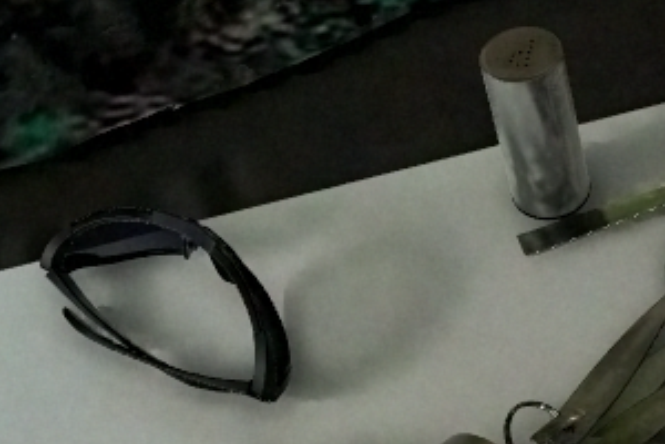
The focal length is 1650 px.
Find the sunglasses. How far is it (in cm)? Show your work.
Location: (85, 243)
Edge pixels: (145, 363), (207, 226)
Apparent span = sqrt((207 - 145)^2 + (363 - 226)^2) = 150 px
True span ≈ 6.2 cm
Distance = focal length * true span / apparent span = 1650 * 6.2 / 150 = 68.2 cm
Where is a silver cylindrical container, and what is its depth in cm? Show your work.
Location: (522, 101)
Edge pixels: (496, 132), (573, 113)
Apparent span = sqrt((573 - 496)^2 + (132 - 113)^2) = 79 px
True span ≈ 3.1 cm
Distance = focal length * true span / apparent span = 1650 * 3.1 / 79 = 64.7 cm
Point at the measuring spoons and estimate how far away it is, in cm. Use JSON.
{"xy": [617, 400], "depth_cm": 61.3}
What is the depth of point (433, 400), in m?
0.642
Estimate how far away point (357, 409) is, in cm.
65.0
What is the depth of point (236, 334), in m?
0.698
